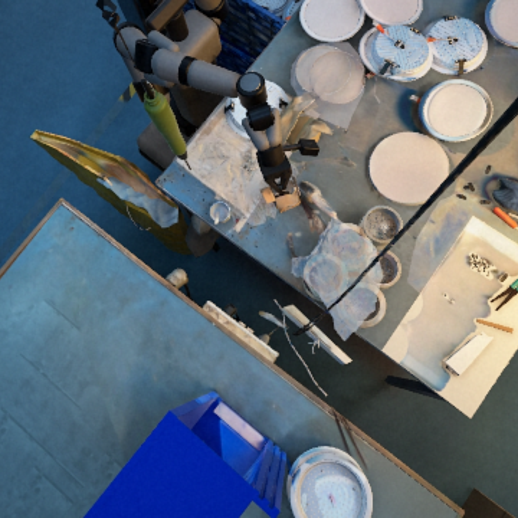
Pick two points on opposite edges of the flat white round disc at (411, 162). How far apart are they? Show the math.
Real size ≈ 20.2 cm
Endpoints: (379, 194), (434, 140)
Apparent size = √((434 − 379)² + (194 − 140)²) = 77 px
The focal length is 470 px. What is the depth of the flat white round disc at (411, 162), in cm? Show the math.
Distance = focal length × real size / apparent size = 470 × 20.2 / 77 = 123.3 cm
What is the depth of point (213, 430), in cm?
112.4
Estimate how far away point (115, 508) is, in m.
0.714
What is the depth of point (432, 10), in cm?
129.6
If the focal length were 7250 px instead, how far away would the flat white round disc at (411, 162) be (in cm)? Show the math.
Distance = focal length × real size / apparent size = 7250 × 20.2 / 77 = 1901.9 cm
